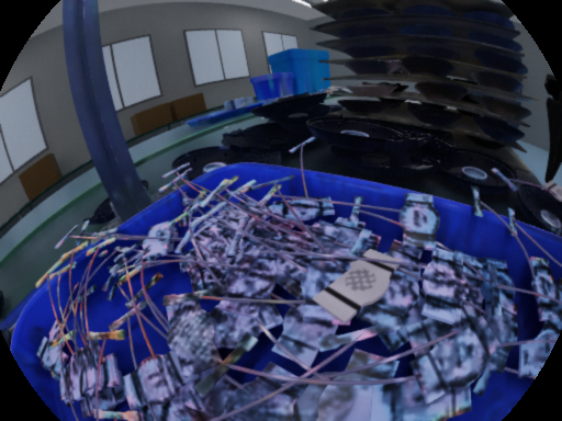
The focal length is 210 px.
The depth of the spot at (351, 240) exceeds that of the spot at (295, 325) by 2.6 cm.
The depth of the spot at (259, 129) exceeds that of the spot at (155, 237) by 21.8 cm.
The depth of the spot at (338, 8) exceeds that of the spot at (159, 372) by 19.2 cm.
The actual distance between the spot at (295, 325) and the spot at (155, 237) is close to 10.7 cm.
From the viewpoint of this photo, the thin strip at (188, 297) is 8.5 cm away.
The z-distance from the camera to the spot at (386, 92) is 28.4 cm.
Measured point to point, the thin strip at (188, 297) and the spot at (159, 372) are 3.9 cm apart.
